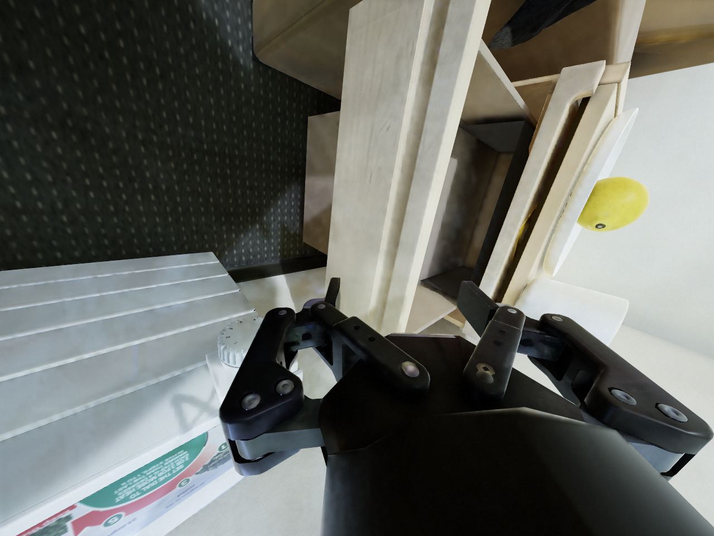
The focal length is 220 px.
Operator: Need depth of the yellow lemon at (627, 194) from the camera.
Options: 261 mm | 1046 mm | 415 mm | 659 mm
Robot: 261 mm
Operator: What is the depth value of the white plate at (594, 170)?
Options: 277 mm | 147 mm
Robot: 277 mm
Operator: The surface at (604, 101) and the surface at (656, 39): which one is nearer to the camera?
Options: the surface at (656, 39) | the surface at (604, 101)
Robot: the surface at (604, 101)
